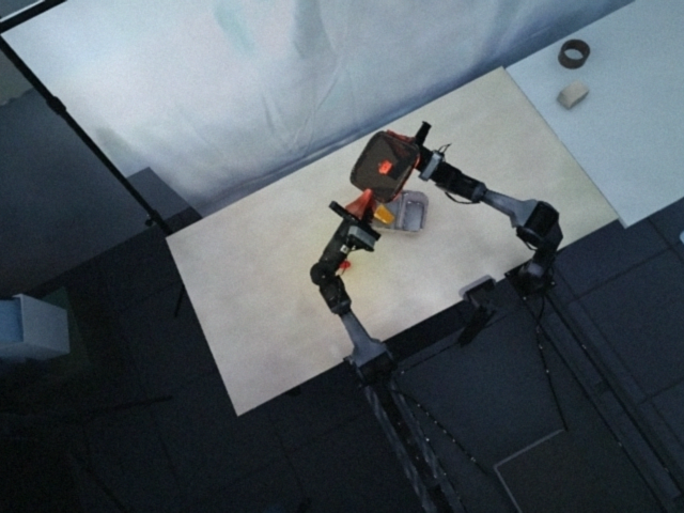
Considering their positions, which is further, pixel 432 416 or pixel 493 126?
pixel 493 126

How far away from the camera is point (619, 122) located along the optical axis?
1.872m

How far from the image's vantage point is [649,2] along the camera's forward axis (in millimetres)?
2012

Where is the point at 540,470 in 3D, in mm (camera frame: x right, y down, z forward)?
(560, 607, 1509)

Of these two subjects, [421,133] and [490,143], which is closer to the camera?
[421,133]

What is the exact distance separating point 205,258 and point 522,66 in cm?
136.4

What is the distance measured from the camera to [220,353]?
1756 mm

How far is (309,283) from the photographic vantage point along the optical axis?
70.97 inches

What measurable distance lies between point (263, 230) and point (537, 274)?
92.4 centimetres

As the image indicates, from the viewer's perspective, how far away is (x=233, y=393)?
171.0cm

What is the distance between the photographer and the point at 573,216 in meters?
1.789

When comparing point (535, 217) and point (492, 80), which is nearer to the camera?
point (535, 217)

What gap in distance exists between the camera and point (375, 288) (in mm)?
1776

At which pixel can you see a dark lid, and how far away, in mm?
(395, 165), 1233 mm

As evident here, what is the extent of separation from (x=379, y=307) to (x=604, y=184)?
34.06 inches

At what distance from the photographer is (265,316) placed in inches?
70.12

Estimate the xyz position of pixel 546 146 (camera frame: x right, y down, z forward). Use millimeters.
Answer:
(718, -385, 1876)

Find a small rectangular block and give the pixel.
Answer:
(570, 100)

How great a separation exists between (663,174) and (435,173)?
3.043 ft
